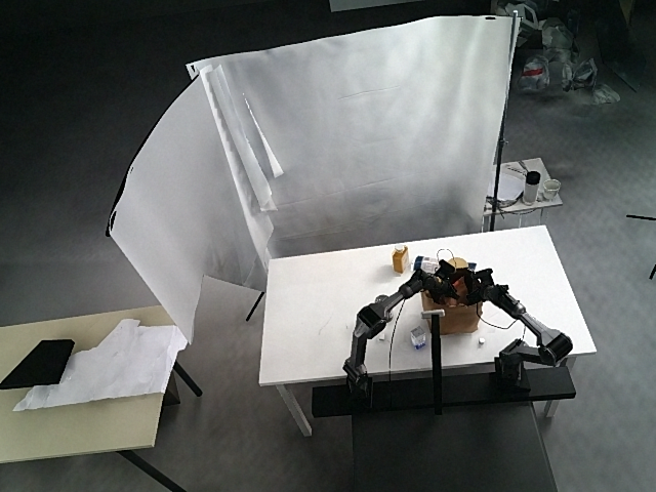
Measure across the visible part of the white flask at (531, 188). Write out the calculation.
Physical size: about 17.8 cm
Opposite edges: (529, 202), (534, 171)
Size in pixels = sqrt((534 - 529)^2 + (202 - 171)^2) = 31 px
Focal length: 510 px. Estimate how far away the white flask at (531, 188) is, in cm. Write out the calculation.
Depth = focal length * physical size / size in pixels = 510 * 17.8 / 31 = 292.8 cm
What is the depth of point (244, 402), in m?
2.977
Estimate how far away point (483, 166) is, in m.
2.545
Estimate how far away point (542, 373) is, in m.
2.038
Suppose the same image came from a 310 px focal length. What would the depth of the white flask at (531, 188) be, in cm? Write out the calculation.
Depth = focal length * physical size / size in pixels = 310 * 17.8 / 31 = 178.0 cm
